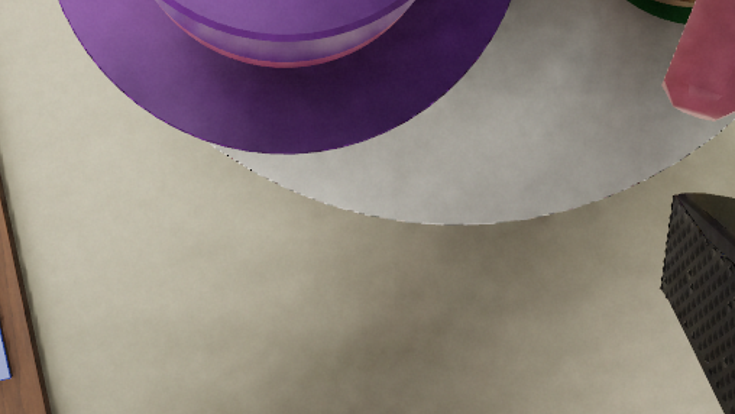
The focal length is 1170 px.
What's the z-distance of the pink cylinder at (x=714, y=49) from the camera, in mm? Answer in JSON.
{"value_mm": 189}
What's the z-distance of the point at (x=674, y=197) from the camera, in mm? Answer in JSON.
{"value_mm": 108}
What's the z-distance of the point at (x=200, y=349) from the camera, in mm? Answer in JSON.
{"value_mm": 331}
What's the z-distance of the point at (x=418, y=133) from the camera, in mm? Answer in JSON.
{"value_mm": 251}
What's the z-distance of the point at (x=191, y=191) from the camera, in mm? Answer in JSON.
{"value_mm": 329}
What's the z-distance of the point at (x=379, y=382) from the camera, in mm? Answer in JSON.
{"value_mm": 335}
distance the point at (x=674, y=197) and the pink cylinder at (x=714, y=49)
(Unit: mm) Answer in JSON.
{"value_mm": 89}
